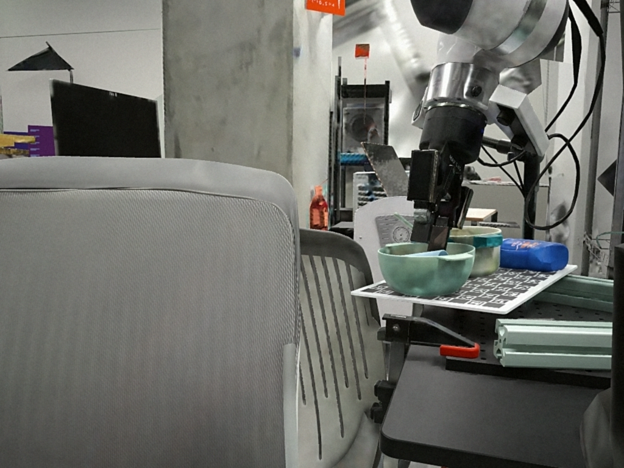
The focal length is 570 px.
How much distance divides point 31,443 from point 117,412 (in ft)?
0.315

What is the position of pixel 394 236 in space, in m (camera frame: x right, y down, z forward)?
(0.210, 0.007, 1.440)

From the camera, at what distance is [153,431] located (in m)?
0.573

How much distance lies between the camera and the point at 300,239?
72.2 centimetres

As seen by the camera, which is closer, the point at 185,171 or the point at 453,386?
the point at 453,386

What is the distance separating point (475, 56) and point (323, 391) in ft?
1.684

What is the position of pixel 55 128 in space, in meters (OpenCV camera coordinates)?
(-1.014, -0.419, 2.242)

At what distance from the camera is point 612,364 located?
0.145 m

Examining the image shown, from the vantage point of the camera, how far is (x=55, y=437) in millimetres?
587

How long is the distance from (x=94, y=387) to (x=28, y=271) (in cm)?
14.3

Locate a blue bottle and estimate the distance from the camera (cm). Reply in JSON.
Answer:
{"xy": [528, 255], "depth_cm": 79.7}

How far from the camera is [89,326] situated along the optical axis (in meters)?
0.594

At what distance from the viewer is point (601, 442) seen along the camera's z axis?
0.151m

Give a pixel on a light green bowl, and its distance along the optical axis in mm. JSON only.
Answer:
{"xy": [429, 276], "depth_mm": 652}

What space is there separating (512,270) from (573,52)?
299 mm

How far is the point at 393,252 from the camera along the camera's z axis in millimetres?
754

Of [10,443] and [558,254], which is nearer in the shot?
[10,443]

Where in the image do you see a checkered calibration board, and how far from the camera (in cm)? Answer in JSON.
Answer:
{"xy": [523, 283], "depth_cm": 72.2}

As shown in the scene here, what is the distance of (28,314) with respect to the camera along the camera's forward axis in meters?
0.594

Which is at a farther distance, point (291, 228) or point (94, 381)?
point (94, 381)
